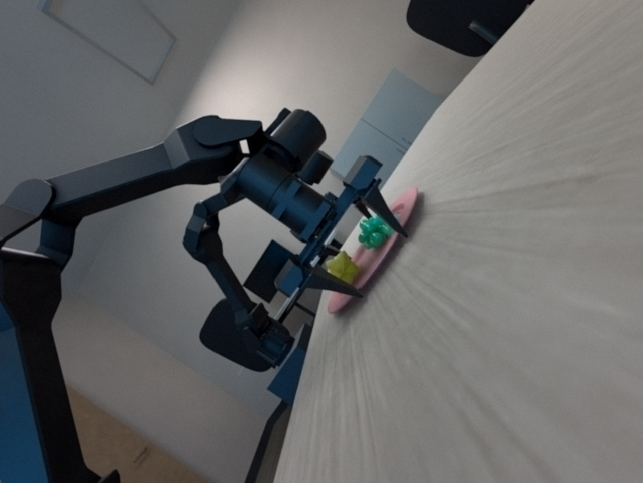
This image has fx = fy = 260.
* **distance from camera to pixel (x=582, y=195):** 11.8 cm
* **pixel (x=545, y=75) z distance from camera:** 24.4 cm
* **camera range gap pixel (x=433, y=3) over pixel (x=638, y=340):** 138.7 cm
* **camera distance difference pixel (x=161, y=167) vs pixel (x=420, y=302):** 9.7 cm
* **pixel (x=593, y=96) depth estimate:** 15.7 cm
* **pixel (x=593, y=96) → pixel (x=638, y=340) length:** 16.2 cm
